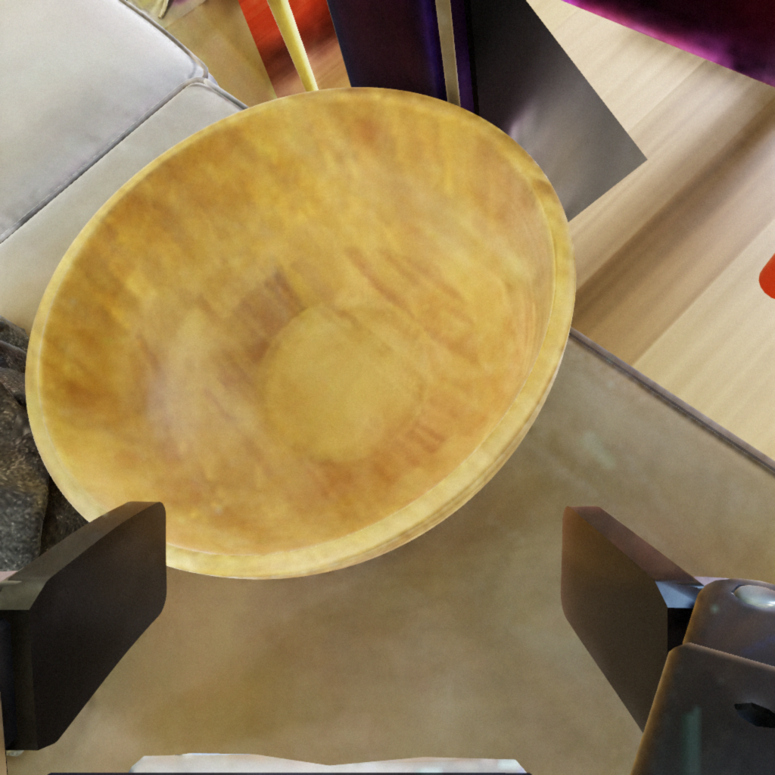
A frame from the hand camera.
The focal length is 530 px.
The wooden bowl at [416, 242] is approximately 27 cm in width.
